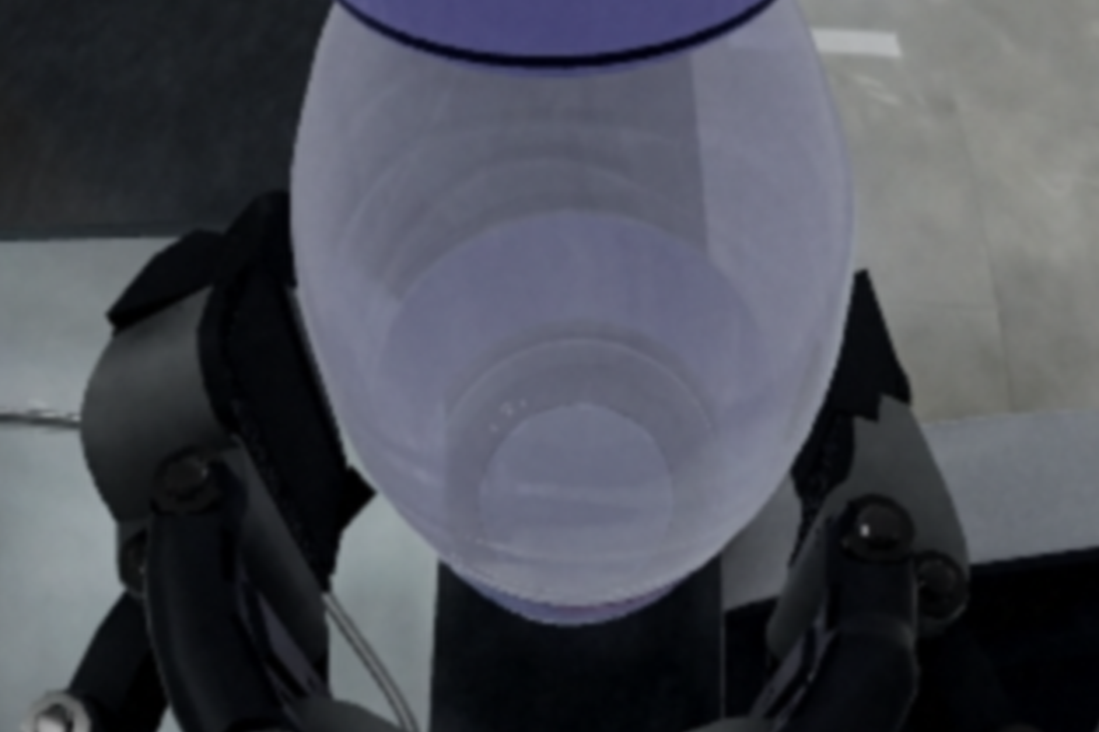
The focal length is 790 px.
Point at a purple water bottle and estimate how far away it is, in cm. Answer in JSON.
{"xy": [663, 264], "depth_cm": 5.4}
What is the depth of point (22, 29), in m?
0.335
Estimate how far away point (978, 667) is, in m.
0.075
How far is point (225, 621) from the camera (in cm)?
6.4
